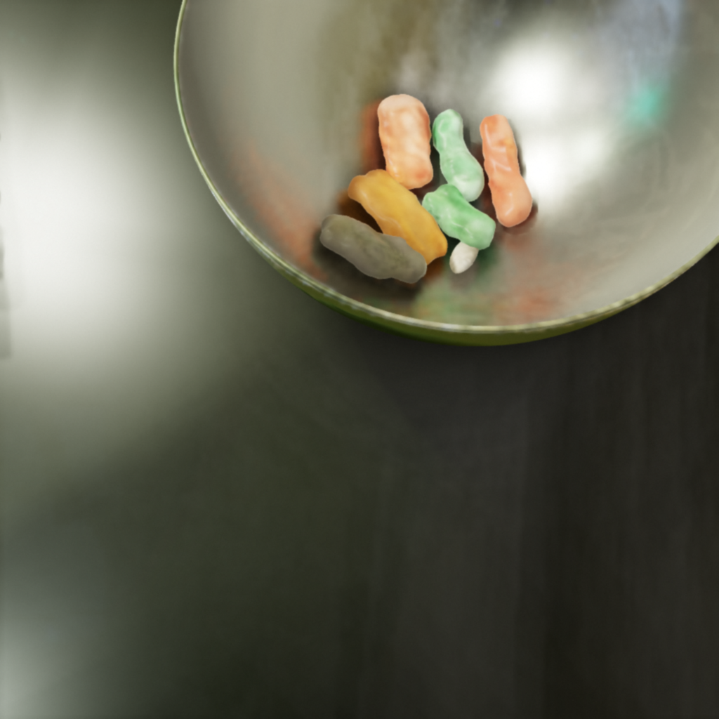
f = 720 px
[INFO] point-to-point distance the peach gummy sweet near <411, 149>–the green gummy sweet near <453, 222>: 2.3 cm
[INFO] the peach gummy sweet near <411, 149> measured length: 2.5 cm
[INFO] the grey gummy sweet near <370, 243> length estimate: 2.7 cm
